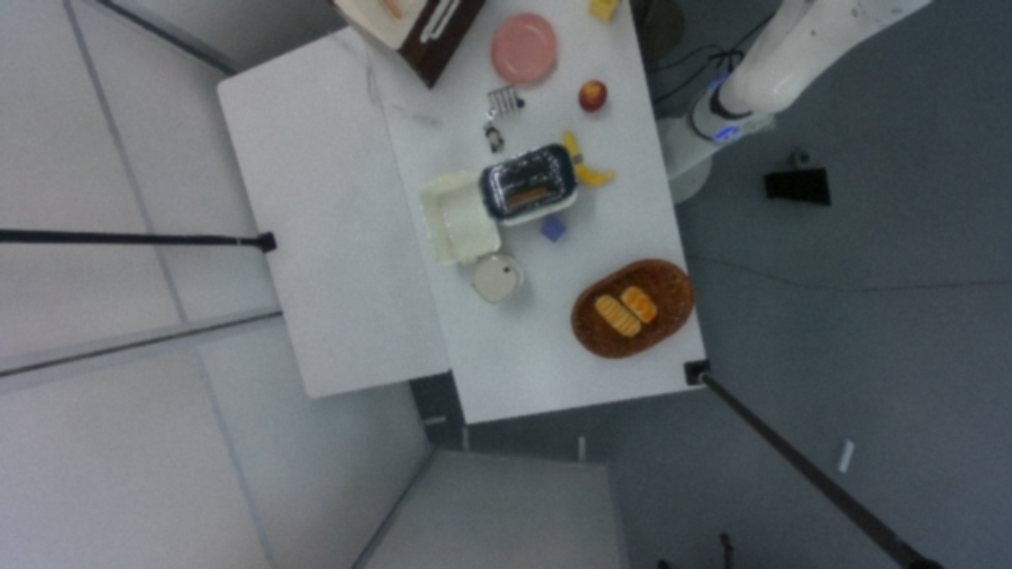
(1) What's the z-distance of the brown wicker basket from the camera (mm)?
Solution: Roughly 1039 mm.
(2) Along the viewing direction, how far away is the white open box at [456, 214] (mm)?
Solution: Roughly 1082 mm.
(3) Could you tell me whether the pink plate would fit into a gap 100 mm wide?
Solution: Nope.
